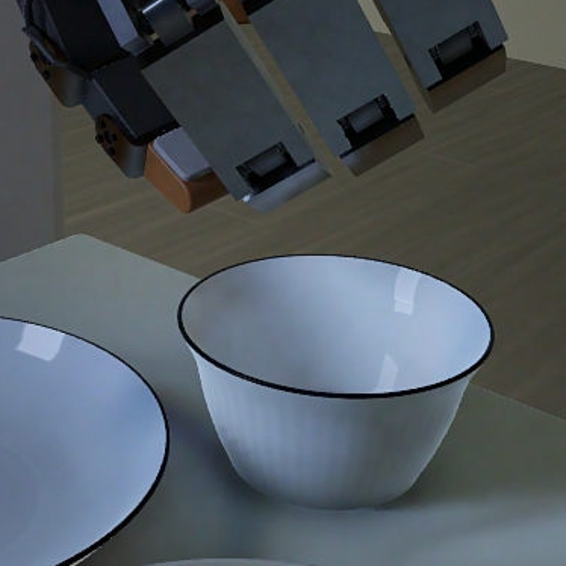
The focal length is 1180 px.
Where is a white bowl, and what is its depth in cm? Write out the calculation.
Pixel: (347, 422)
Endpoints: (201, 382), (468, 382)
Size in pixels = 468 − 201 = 267 px
Physical size ≈ 9.0 cm
Distance from the camera = focal length × physical size / size in pixels = 1180 × 9.0 / 267 = 39.8 cm
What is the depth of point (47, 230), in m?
1.791
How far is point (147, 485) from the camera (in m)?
0.377
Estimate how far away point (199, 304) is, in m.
0.444
